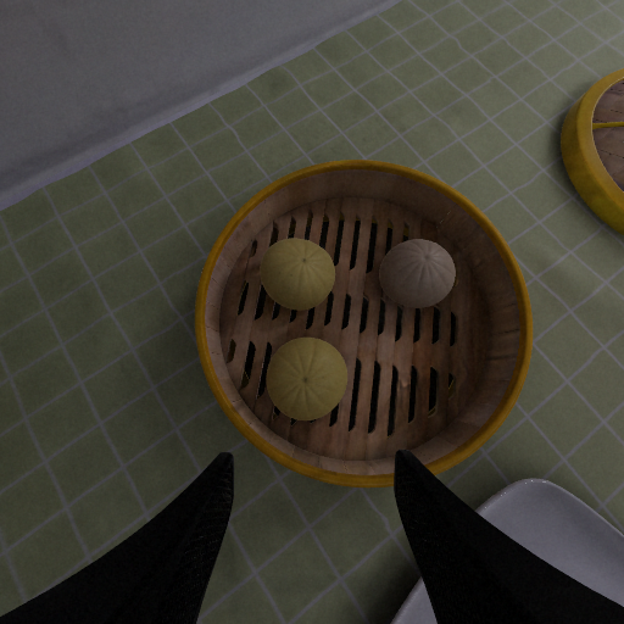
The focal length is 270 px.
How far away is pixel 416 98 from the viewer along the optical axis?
0.291 m

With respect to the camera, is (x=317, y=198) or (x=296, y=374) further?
(x=317, y=198)

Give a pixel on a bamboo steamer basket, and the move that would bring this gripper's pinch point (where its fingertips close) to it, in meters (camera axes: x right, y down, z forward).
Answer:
(312, 190), offset (-0.001, -0.166, 0.107)

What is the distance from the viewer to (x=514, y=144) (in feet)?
0.916

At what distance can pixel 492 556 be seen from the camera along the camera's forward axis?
2.40 inches

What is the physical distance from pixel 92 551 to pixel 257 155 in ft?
1.191

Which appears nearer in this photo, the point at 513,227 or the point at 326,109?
the point at 513,227

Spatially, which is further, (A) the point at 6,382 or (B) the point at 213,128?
(B) the point at 213,128

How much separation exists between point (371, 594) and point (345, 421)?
12.4cm

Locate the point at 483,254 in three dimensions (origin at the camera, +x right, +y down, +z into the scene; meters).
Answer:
(0.129, -0.044, 0.200)

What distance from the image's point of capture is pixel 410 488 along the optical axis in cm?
9.6

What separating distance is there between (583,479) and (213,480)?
28.0 centimetres

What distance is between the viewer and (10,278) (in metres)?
0.242

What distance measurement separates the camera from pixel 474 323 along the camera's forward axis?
207 mm

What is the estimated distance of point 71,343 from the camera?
0.230 m

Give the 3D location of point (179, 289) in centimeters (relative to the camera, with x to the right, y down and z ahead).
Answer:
(-12.0, -2.1, 24.1)

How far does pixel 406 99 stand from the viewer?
0.290 m

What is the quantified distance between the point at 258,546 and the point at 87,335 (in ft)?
0.725

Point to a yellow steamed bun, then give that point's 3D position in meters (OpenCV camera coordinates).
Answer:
(300, 362), at (-0.007, 0.032, 0.166)
